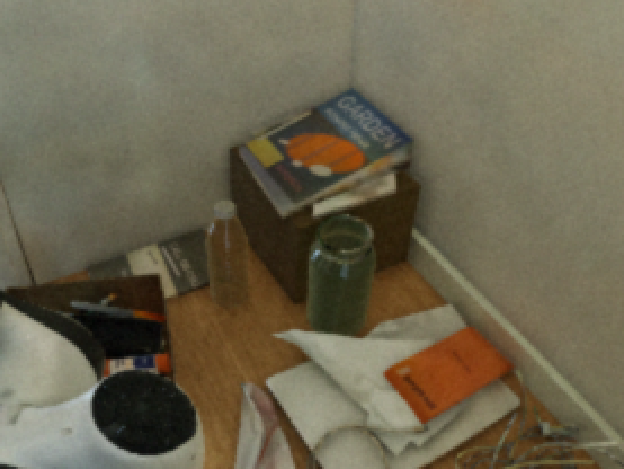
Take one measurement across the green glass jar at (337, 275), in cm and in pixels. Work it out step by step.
Real span ≈ 8.7 cm
Endpoints: (308, 274), (373, 277)
Span in pixels = √((373 - 308)² + (277 - 274)²) = 65 px
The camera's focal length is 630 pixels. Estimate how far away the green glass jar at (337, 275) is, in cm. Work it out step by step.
Depth = focal length · real span / span in pixels = 630 · 8.7 / 65 = 84.3 cm
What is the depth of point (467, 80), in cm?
77.8
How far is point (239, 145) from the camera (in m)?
1.01
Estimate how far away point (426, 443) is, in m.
0.71
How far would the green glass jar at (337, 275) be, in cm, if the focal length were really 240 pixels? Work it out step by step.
Depth = focal length · real span / span in pixels = 240 · 8.7 / 65 = 32.1 cm
